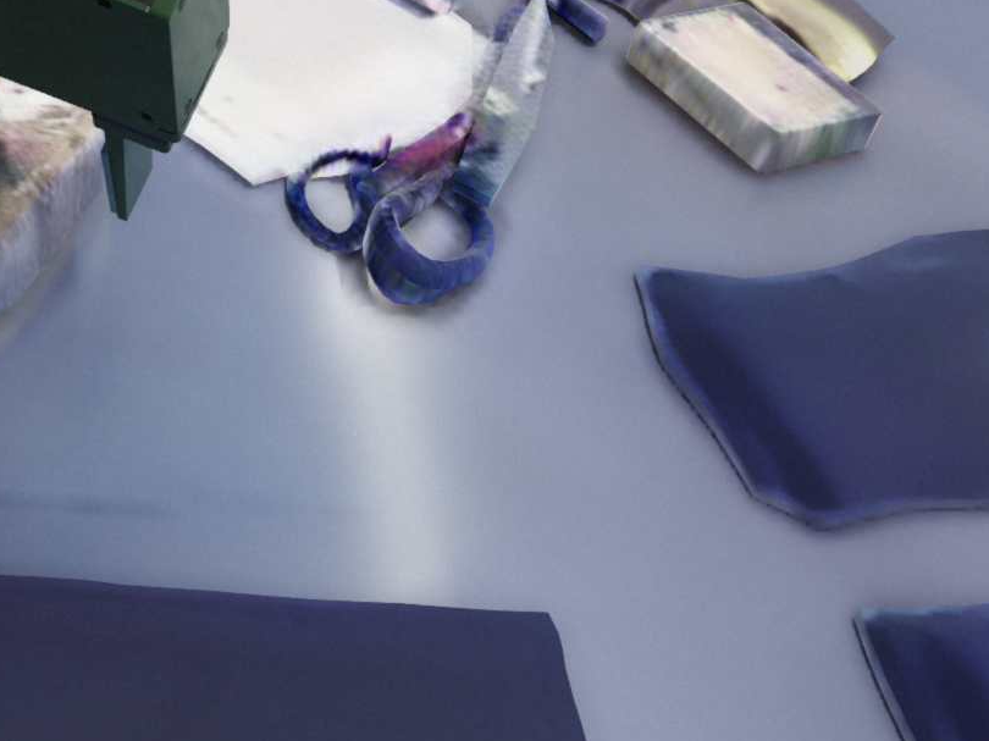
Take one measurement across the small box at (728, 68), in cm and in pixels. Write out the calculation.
Real size: about 11.7 cm
Edge pixels: (662, 17), (837, 154)
Size in pixels = sqrt((837 - 662)^2 + (154 - 17)^2) = 222 px
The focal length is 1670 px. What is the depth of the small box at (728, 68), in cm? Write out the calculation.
Distance = focal length * real size / size in pixels = 1670 * 11.7 / 222 = 88.0 cm
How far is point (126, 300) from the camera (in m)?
0.623
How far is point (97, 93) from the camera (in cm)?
50.6
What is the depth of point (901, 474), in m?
0.688
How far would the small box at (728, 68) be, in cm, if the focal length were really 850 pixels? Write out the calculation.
Distance = focal length * real size / size in pixels = 850 * 11.7 / 222 = 44.8 cm
